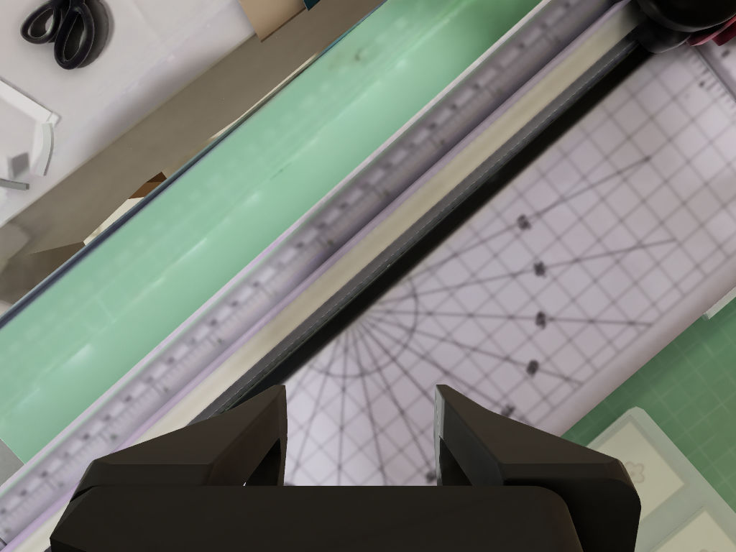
> From this vantage point, how far off is the long white paper strip at <16, 100>? A rough figure will do. Tell me briefly.
Maybe 59 cm.
> From this vantage point, how far off is the black scissors at <70, 18>? A rough figure will do. Tell me briefly.
Maybe 57 cm.
> From this vantage point, how far off is the surface at <504, 22>? A rough figure will do. Tell me briefly.
Maybe 34 cm.
> From this vantage point, how far off is the surface at <712, 419>? A rough figure will do. Tell me briefly.
Maybe 36 cm.
> From this vantage point, how far off is the surface at <511, 501>? A rough figure will do. Tell me briefly.
Maybe 11 cm.
> From this vantage point, how far off is the surface at <426, 297>? A rough figure will do. Tell me briefly.
Maybe 28 cm.
